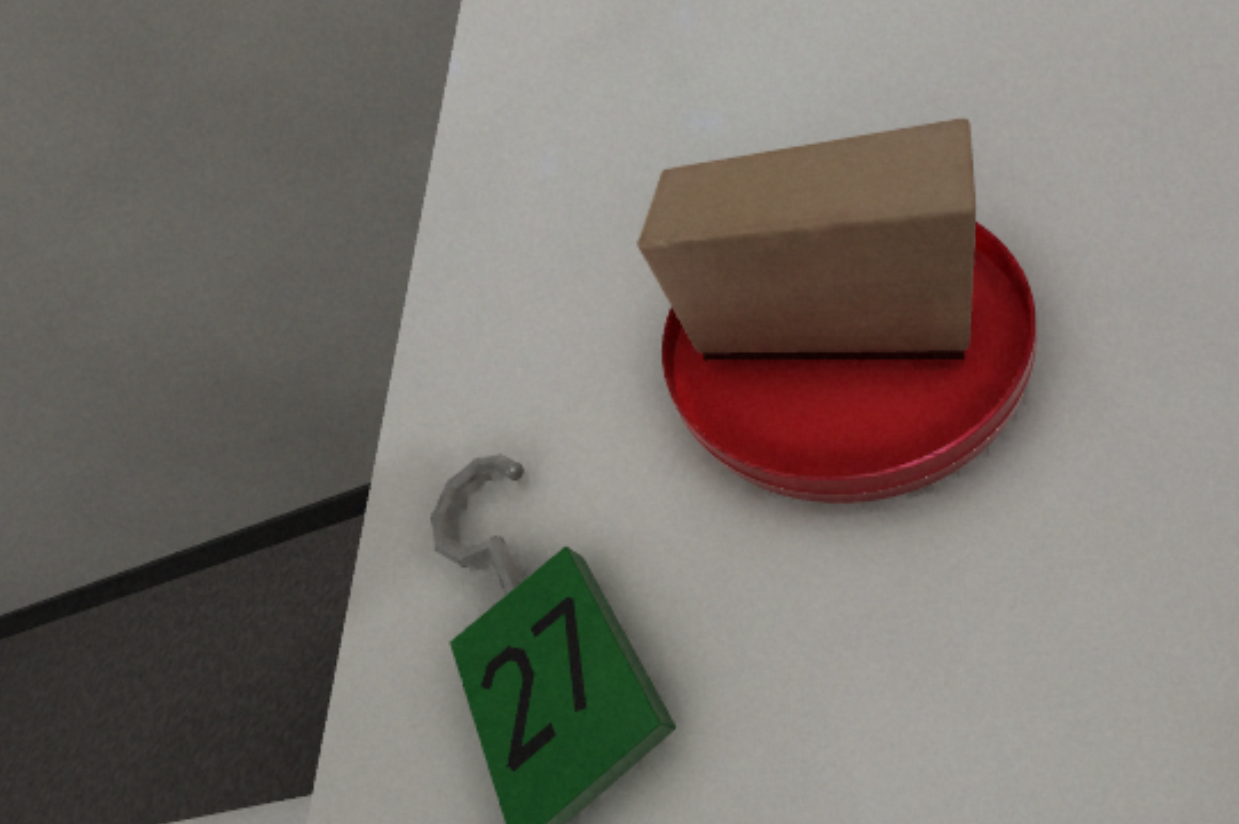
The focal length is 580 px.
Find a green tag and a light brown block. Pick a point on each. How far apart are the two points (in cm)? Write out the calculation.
Green tag: pixel (553, 751), depth ≈ 8.4 cm
Light brown block: pixel (878, 264), depth ≈ 7.8 cm
Offset across the image ≈ 8.3 cm
Depth offset = 8.4 - 7.8 = 0.6 cm
Total distance = √(offset across the image² + depth offset²) = √(8.3² + 0.6²) = 8.3 cm
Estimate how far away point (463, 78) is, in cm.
27.6
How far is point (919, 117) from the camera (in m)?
0.14
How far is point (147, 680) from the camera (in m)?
1.16
